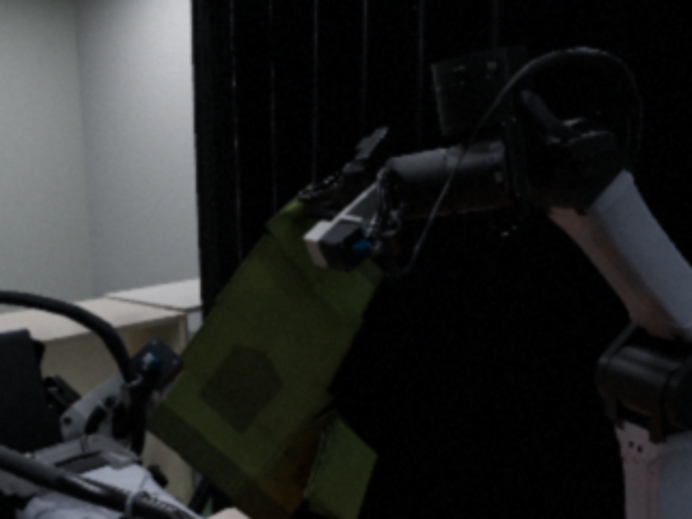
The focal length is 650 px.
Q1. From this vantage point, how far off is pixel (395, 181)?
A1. I'd say 0.57m.

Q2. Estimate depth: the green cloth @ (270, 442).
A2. About 0.69m from the camera.

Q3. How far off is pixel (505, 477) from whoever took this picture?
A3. The depth is 1.94m.

